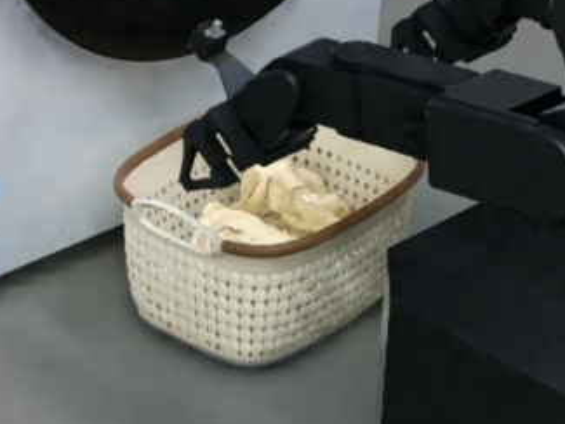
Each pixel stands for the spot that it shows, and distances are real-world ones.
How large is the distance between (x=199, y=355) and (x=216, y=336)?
0.144ft

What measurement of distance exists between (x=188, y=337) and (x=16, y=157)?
0.243m

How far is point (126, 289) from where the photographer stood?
11.729 feet

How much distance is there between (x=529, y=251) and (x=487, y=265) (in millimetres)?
47

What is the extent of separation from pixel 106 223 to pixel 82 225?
0.034 metres

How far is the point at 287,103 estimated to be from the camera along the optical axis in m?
3.164

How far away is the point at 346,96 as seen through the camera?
3.127 m

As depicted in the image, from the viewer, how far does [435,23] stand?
3.413 meters

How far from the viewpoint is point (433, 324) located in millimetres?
3075

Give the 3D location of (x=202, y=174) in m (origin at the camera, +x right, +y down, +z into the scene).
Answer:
(-0.081, -0.038, 3.590)

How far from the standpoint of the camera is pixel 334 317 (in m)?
3.485

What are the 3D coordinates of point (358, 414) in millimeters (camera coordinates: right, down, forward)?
(73, 194, 3398)

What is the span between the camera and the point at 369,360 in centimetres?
348.0

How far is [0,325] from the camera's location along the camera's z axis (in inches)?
138.03

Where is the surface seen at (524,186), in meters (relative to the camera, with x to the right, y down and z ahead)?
(0.202, -0.021, 2.962)

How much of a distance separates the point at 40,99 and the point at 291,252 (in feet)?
0.976

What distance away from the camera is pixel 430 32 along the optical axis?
134.15 inches
